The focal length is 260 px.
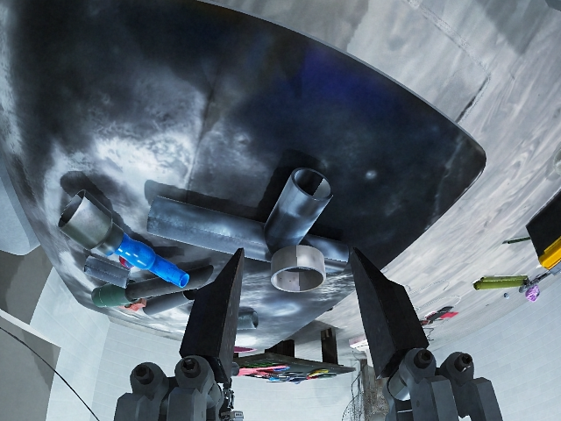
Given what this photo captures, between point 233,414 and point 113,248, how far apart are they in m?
0.530

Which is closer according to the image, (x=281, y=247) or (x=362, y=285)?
(x=362, y=285)

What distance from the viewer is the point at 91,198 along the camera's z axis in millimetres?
189

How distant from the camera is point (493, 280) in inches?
36.46

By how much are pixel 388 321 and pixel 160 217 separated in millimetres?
172

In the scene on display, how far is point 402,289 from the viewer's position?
0.274ft

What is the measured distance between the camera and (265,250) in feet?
0.686

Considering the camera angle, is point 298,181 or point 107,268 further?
point 107,268

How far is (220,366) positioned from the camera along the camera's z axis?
6.6 centimetres

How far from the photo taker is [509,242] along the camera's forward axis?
2.368 feet

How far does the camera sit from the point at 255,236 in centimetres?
20.7

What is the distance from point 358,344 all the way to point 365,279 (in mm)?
1586

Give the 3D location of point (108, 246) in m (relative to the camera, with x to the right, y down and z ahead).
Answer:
(-0.160, 0.034, 0.206)

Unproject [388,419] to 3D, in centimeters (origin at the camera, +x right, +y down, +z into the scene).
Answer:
(3.5, 6.8, 6.1)

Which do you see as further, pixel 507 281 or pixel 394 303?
pixel 507 281

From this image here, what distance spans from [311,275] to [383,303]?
0.146 meters

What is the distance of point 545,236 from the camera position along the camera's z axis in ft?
1.863
